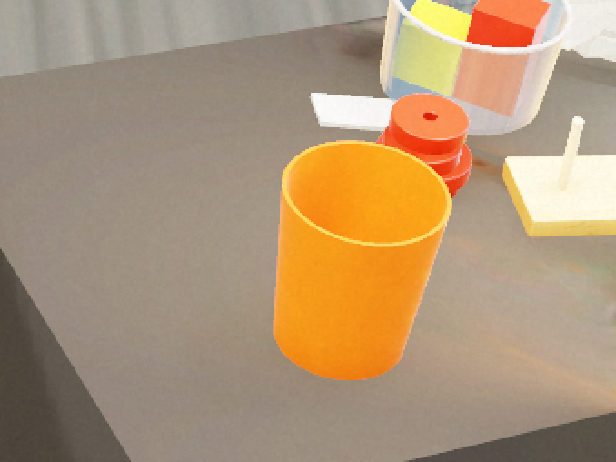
Query: How far does pixel <555, 197> lie from the point of view of this shot?
[a] 143 centimetres
[b] 66 centimetres
[c] 311 centimetres
[d] 30 centimetres
Result: a
Query: How far is the orange cup at <367, 304> from me, looking through this camera?
[a] 200 centimetres
[b] 128 centimetres
Result: b
Query: pixel <435, 242> or pixel <533, 11> nearer to camera
[a] pixel <435, 242>
[b] pixel <533, 11>
Result: a
